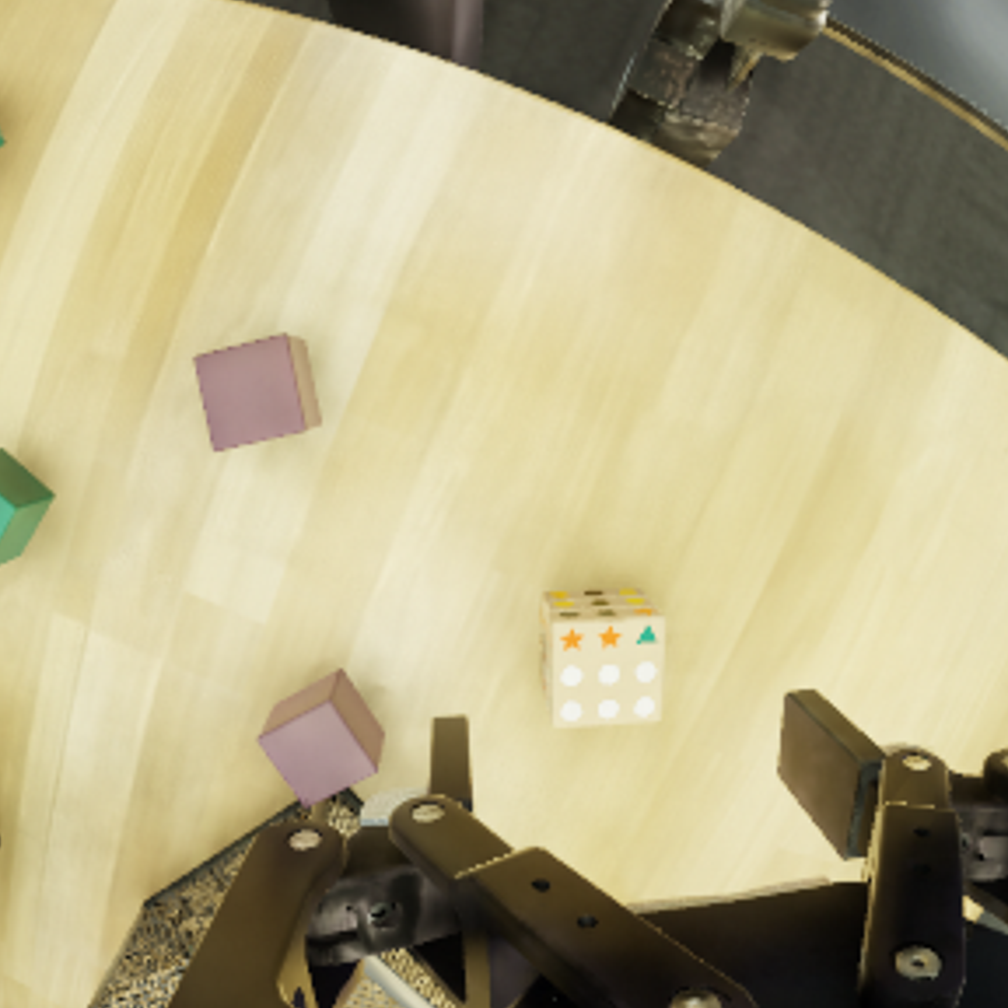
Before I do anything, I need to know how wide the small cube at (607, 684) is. Probably around 32 mm.
